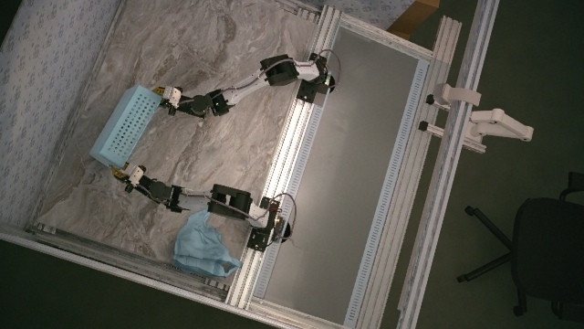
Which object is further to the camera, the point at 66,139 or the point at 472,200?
the point at 472,200

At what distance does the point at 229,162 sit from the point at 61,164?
59.7cm

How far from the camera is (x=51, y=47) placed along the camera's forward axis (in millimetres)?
1678

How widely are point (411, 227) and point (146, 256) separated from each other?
1585 mm

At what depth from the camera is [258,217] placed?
2045 millimetres

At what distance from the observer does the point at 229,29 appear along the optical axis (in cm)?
240.5

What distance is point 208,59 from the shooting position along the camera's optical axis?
2366mm

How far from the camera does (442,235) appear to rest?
10.859 feet

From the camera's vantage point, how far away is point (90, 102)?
2239 millimetres

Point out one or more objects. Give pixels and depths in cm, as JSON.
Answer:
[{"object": "light blue plastic basket", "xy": [126, 108], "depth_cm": 204.8}]

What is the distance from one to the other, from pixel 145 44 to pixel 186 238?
74.9 centimetres

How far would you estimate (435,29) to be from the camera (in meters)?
3.51

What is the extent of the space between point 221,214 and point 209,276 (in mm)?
427

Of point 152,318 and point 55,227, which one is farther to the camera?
point 152,318

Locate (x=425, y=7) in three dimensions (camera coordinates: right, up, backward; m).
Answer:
(0.579, 0.678, -2.669)

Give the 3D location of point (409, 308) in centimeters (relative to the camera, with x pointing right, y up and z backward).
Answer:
(25.5, -31.2, -133.7)

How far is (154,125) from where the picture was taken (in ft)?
7.47

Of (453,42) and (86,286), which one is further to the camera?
(86,286)
